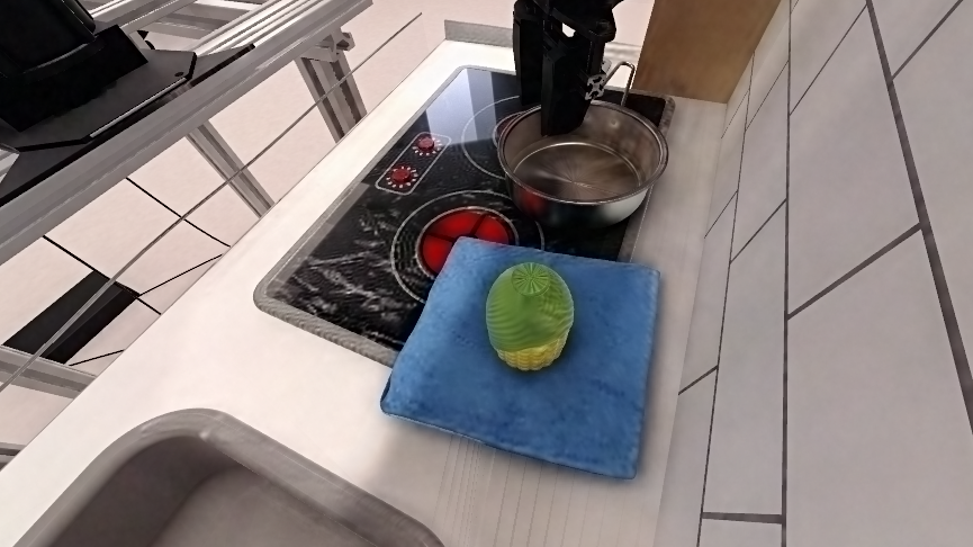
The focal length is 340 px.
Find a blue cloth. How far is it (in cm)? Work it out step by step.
Pixel: (440, 378)
Edge pixels: (409, 336), (647, 374)
Size in the image = sqrt((647 - 409)^2 + (374 - 336)^2) = 241 px
Actual size: about 11.2 cm
Depth = focal length * actual size / size in the image = 340 * 11.2 / 241 = 15.8 cm
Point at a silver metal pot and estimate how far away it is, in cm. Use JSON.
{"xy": [587, 173], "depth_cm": 22.6}
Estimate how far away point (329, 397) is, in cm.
16.3
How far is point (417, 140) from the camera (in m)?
0.260
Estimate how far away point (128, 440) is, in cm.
15.2
